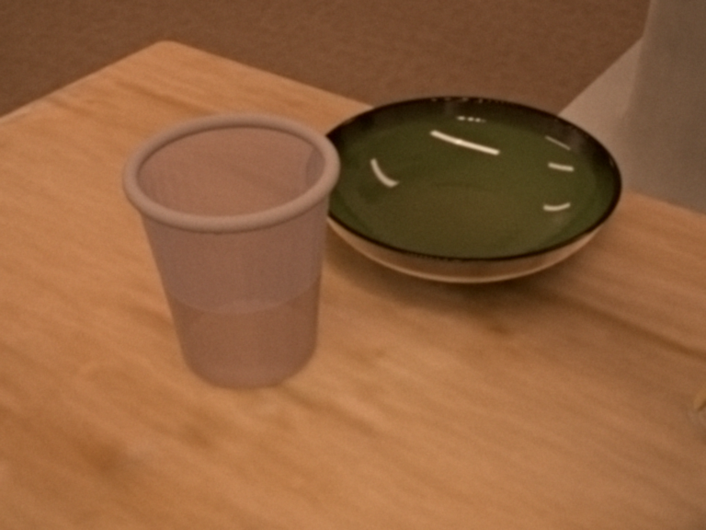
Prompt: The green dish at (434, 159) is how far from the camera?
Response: The green dish at (434, 159) appears at a camera distance of 0.68 metres.

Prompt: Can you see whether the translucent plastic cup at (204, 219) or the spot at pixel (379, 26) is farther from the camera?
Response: Measured from the camera, the farther of the translucent plastic cup at (204, 219) and the spot at pixel (379, 26) is the spot at pixel (379, 26).

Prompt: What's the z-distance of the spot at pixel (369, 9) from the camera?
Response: The estimated depth of the spot at pixel (369, 9) from the camera is 2.06 metres.

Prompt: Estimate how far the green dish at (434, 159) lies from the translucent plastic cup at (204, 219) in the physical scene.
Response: The translucent plastic cup at (204, 219) and the green dish at (434, 159) are 0.28 metres apart.

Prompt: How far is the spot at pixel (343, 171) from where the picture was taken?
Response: The estimated depth of the spot at pixel (343, 171) from the camera is 0.65 metres.

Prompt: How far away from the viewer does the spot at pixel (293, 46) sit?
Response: Measured from the camera, the spot at pixel (293, 46) is 1.91 metres away.

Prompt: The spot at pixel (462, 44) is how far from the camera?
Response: By my estimate, the spot at pixel (462, 44) is 1.91 metres from the camera.

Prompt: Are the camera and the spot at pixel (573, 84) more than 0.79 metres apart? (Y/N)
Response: Y

